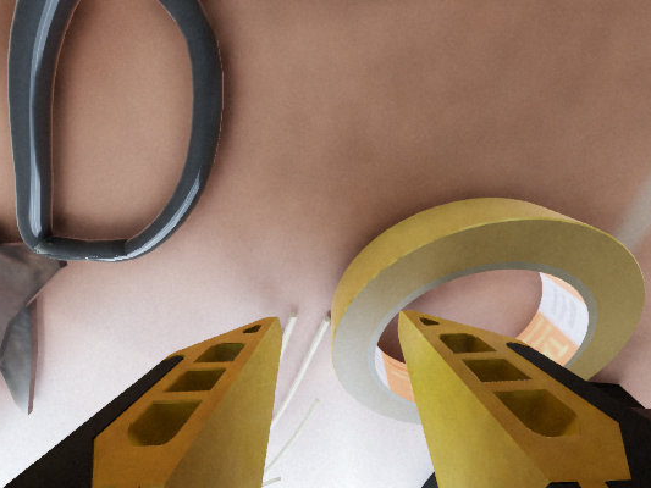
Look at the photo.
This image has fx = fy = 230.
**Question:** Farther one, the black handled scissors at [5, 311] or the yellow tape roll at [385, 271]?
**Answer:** the black handled scissors

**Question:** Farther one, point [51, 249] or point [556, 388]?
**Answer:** point [51, 249]

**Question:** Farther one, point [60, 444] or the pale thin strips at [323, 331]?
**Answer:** the pale thin strips at [323, 331]

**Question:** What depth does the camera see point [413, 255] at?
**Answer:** approximately 2.6 inches

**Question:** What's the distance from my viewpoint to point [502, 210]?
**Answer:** approximately 2.6 inches

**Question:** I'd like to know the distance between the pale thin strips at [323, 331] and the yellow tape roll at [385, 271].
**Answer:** approximately 2.0 inches

